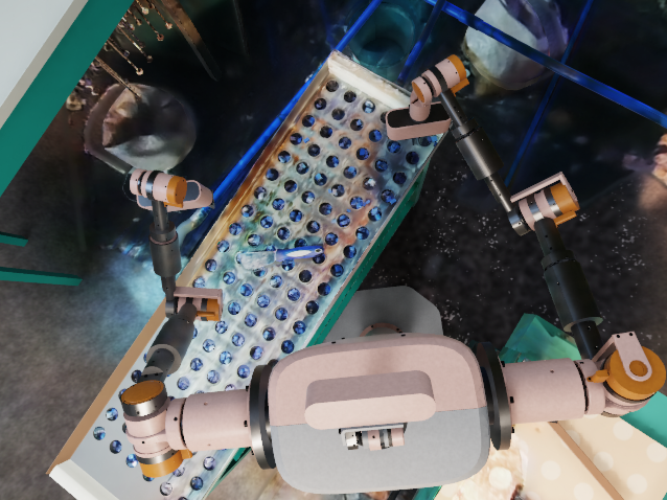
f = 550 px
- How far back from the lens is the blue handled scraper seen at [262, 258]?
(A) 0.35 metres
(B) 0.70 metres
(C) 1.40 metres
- C
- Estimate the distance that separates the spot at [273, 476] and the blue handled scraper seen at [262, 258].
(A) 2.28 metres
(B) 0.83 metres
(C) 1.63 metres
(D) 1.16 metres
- D
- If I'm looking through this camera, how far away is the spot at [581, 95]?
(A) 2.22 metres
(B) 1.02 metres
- A
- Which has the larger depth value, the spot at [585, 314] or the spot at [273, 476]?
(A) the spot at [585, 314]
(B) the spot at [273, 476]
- B
